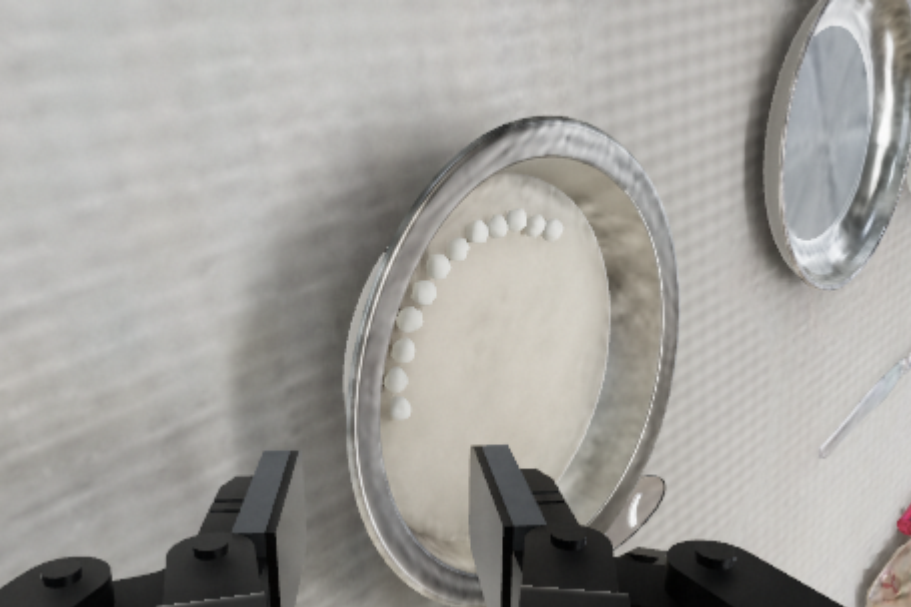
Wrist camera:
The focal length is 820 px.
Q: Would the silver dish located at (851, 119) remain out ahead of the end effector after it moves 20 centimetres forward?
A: yes
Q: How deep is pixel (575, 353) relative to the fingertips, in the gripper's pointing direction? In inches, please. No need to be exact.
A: 4 inches
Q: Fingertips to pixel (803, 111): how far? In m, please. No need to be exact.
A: 0.32 metres
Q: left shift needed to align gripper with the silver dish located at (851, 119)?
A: no
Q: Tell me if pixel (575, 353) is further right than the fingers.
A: yes
